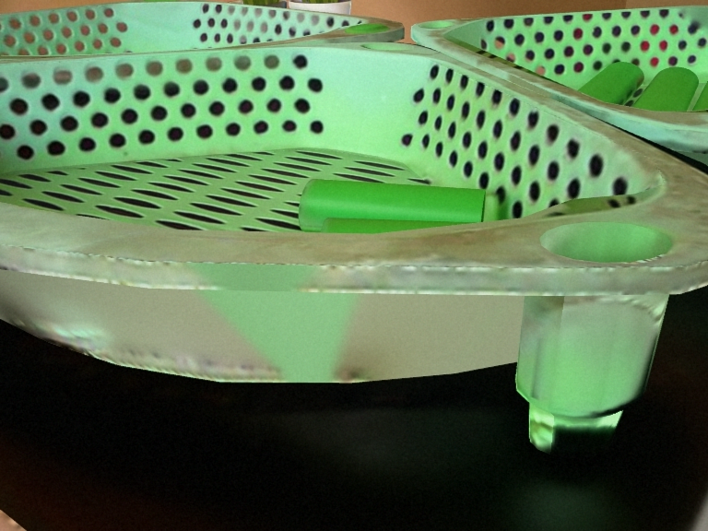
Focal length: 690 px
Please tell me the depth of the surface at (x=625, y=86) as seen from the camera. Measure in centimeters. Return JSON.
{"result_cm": 46.7}

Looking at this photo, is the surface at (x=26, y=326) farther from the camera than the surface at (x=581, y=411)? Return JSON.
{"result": true}

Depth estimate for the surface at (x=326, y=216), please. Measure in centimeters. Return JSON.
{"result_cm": 28.5}

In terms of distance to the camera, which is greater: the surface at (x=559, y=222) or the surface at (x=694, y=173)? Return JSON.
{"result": "surface at (x=694, y=173)"}

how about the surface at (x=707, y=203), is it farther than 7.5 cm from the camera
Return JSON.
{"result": true}

